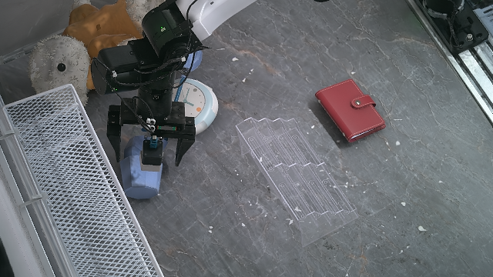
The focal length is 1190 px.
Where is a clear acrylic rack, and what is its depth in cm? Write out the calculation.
Pixel: (300, 162)
Opposite edges: (259, 120), (332, 231)
Span in pixels = sqrt((332 - 259)^2 + (231 - 120)^2) = 133 px
Actual span ≈ 21.7 cm
Distance from the camera = focal length * actual span / span in pixels = 1190 * 21.7 / 133 = 194.2 cm
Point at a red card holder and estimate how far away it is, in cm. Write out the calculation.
Pixel: (343, 99)
Opposite edges: (334, 84), (370, 134)
Span in pixels = sqrt((370 - 334)^2 + (134 - 84)^2) = 62 px
Actual span ≈ 10.8 cm
Distance from the camera = focal length * actual span / span in pixels = 1190 * 10.8 / 62 = 207.3 cm
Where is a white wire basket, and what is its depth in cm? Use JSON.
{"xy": [80, 106], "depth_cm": 155.5}
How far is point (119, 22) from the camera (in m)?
2.02
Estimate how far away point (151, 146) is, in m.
1.81
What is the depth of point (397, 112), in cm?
199.9
